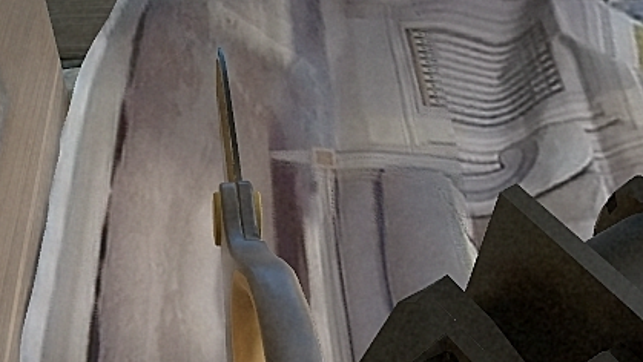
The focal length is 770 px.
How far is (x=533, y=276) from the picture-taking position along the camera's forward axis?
20.2cm

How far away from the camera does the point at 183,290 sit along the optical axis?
0.707 m

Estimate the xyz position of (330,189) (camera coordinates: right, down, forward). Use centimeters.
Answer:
(0.8, 1.2, 84.8)

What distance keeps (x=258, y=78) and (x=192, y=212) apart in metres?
0.227

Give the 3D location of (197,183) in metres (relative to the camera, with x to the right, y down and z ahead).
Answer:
(-0.134, 0.004, 0.816)

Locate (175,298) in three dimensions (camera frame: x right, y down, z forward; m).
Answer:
(-0.136, 0.109, 0.695)

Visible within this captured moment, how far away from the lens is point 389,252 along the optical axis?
81.4cm

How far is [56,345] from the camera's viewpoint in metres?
0.607

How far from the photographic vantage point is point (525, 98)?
38.24 inches

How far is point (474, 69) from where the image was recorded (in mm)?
1001

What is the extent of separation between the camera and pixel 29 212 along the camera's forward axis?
66.5 cm

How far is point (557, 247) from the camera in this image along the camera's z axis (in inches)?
7.51

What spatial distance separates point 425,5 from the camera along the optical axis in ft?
3.583
